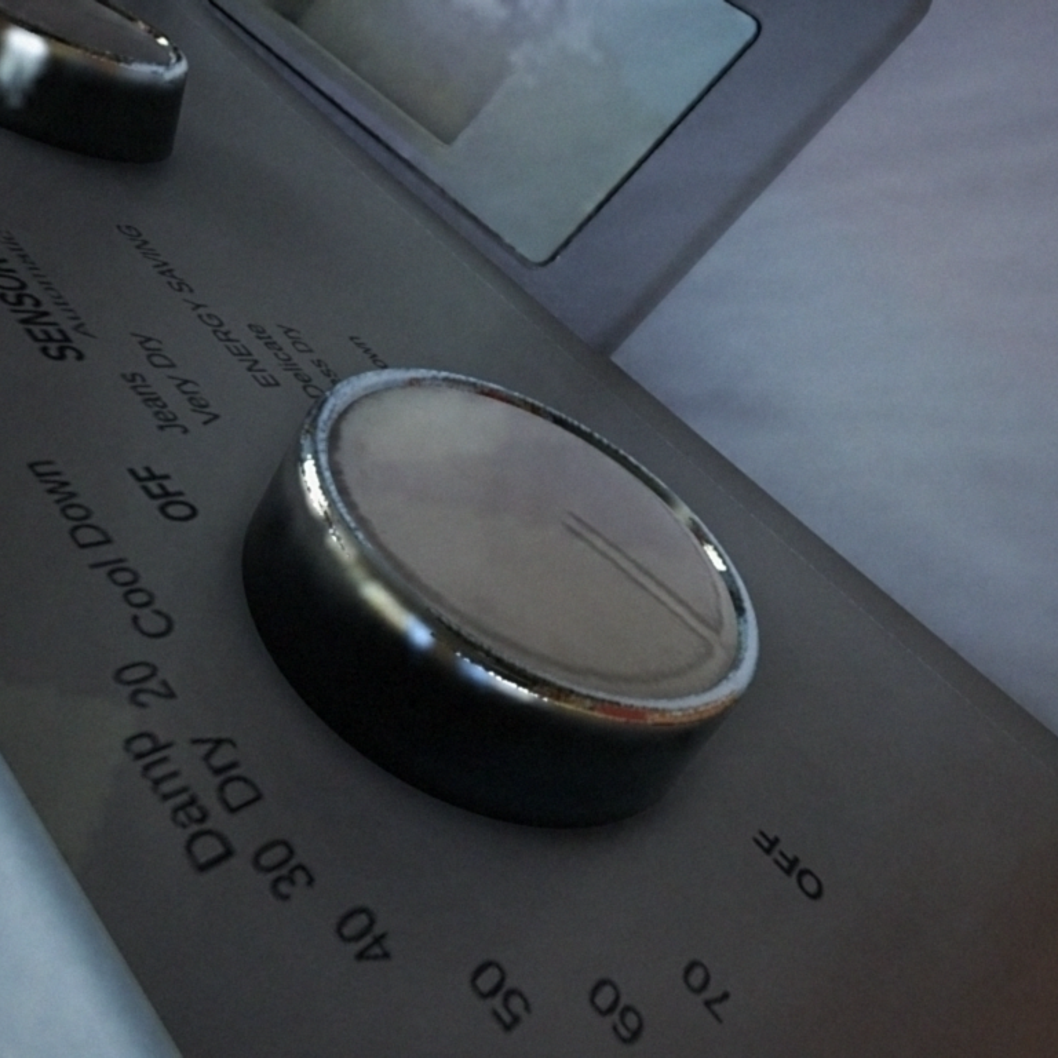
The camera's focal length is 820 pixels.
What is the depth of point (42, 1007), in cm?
6.1
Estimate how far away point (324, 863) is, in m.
0.075
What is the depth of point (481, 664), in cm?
7.9
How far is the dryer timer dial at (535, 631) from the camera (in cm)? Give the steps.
Real size ≈ 5.8 cm
Edge pixels: (280, 461), (705, 745)
Size in the image = √((705 - 280)² + (745 - 461)²) = 511 px
Distance from the camera = focal length × real size / size in the image = 820 × 5.8 / 511 = 9.3 cm
